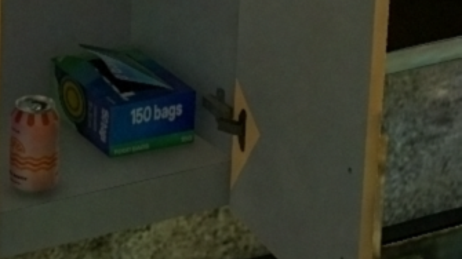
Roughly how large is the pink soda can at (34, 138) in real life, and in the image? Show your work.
Physical span ≈ 13.1 cm
Endpoints: (34, 95), (34, 192)
Span in pixels = 192 - 95 = 97 px
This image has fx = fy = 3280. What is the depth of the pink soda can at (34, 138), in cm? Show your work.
Distance = focal length * physical span / span in pixels = 3280 * 13.1 / 97 = 443.0 cm
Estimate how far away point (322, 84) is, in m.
4.19
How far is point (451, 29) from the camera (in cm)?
445.1
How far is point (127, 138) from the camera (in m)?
4.52
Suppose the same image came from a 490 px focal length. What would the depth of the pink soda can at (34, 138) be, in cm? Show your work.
Distance = focal length * physical span / span in pixels = 490 * 13.1 / 97 = 66.2 cm
